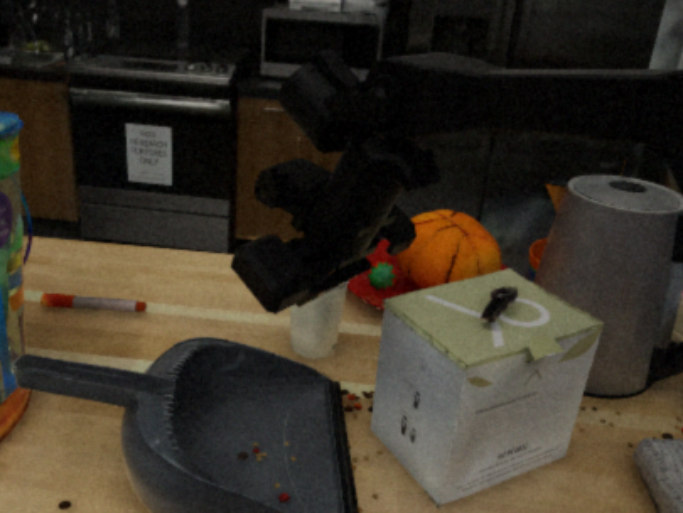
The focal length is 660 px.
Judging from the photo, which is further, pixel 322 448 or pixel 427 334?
pixel 322 448

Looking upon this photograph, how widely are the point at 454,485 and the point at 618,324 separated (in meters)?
0.27

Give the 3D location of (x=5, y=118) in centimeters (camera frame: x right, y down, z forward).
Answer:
(-35.3, -14.4, 66.6)

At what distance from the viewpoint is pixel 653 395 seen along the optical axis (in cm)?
79.0

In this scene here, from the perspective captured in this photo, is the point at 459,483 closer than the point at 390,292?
Yes

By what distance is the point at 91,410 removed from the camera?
67.2 centimetres

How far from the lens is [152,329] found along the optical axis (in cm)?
82.0

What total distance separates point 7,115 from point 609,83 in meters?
0.58

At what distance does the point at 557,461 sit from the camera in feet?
2.21

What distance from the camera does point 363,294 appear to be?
910 mm

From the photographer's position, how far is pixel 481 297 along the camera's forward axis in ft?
2.11

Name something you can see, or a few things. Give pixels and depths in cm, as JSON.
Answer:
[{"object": "grey dustpan", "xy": [164, 461], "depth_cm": 51.9}, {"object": "white cardboard box", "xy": [500, 378], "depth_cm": 56.6}]

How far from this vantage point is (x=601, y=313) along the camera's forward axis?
0.74m

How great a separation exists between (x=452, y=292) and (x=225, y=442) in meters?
0.26

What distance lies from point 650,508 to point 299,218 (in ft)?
1.34

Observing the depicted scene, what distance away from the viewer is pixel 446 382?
564 mm

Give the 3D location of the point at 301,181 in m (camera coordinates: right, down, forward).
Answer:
(-0.037, -0.066, 0.580)
